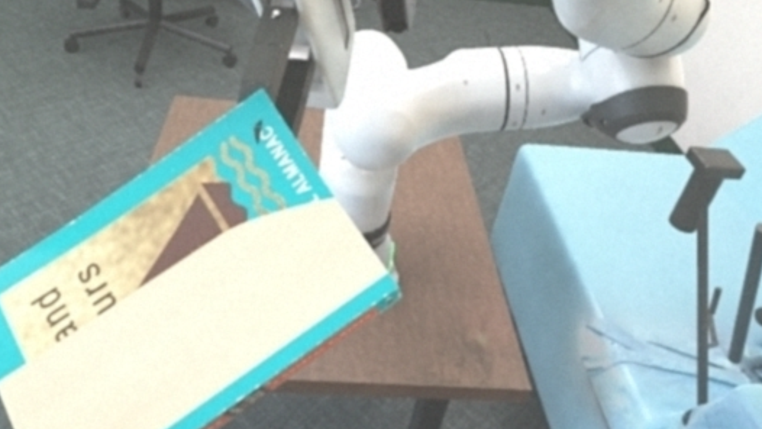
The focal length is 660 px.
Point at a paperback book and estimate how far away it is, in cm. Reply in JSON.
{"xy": [210, 242], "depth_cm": 36.0}
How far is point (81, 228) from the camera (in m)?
0.367
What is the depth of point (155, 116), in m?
2.258
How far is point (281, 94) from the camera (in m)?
0.435
